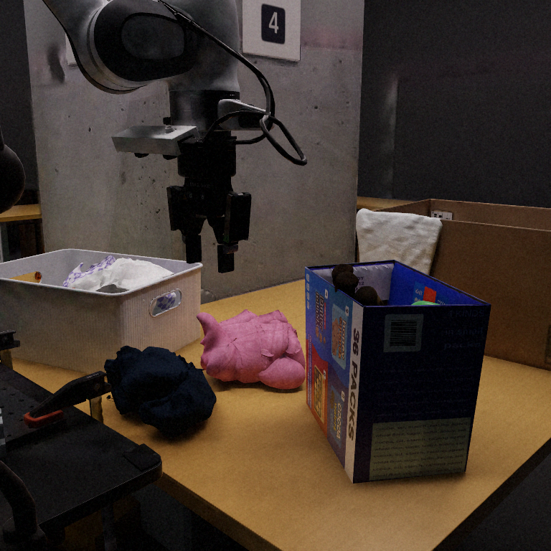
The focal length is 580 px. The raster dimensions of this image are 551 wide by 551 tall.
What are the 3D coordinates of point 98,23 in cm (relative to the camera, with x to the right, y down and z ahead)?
(-18.9, -27.0, 62.4)

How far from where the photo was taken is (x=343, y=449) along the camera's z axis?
76.7 centimetres

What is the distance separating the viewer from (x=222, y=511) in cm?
67.6

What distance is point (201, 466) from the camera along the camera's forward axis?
0.767m

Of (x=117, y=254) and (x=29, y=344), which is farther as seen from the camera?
(x=117, y=254)

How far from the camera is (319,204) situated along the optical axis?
181.7cm

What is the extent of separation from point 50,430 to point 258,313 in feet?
2.654

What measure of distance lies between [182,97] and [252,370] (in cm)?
49.2

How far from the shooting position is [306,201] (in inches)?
69.66

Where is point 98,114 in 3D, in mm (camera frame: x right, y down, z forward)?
(-481, -438, 1589)

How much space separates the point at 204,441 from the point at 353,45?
4.621 ft

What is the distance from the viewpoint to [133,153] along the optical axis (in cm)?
150.7

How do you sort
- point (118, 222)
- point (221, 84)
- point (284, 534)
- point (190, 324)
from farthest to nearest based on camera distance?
point (118, 222) → point (190, 324) → point (221, 84) → point (284, 534)

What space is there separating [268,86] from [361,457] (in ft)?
1.494

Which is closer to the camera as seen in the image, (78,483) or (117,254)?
(78,483)

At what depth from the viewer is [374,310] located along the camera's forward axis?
689 millimetres

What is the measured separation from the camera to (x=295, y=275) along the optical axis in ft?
5.857
